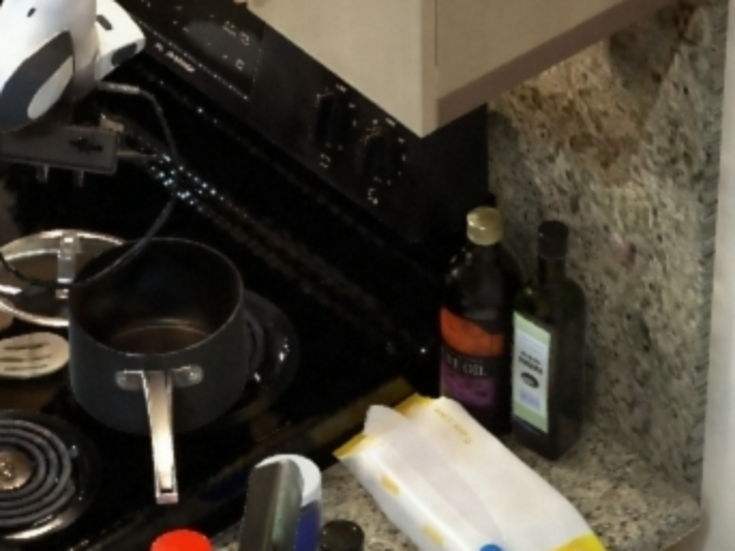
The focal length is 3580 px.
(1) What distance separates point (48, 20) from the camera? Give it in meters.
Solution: 3.30 meters
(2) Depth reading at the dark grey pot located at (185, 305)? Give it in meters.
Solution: 3.59 meters
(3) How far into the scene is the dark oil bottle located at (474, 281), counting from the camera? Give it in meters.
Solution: 3.44 meters
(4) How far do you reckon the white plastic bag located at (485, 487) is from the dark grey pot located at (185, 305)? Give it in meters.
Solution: 0.38 meters
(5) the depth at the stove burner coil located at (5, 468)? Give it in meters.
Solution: 3.45 meters
